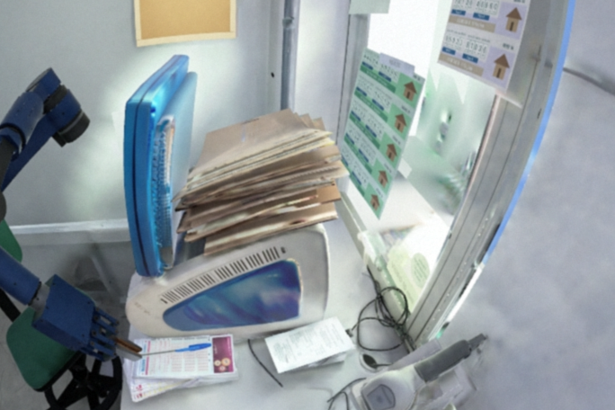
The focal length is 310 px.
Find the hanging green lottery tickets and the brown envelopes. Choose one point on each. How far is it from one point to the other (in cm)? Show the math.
Hanging green lottery tickets: at (381, 104), depth ≈ 65.0 cm
Brown envelopes: at (301, 155), depth ≈ 49.4 cm
Gap in the image plane ≈ 22.2 cm
Depth gap = 65.0 − 49.4 = 15.6 cm
Distance = √(gap in the image plane² + depth gap²) = √(22.2² + 15.6²) = 27.1 cm
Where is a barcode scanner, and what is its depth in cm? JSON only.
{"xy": [396, 386], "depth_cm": 33.5}
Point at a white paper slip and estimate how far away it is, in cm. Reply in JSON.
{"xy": [328, 335], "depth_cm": 57.2}
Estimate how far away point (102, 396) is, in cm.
101.1
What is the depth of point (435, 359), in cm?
34.5
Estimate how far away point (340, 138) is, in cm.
93.5
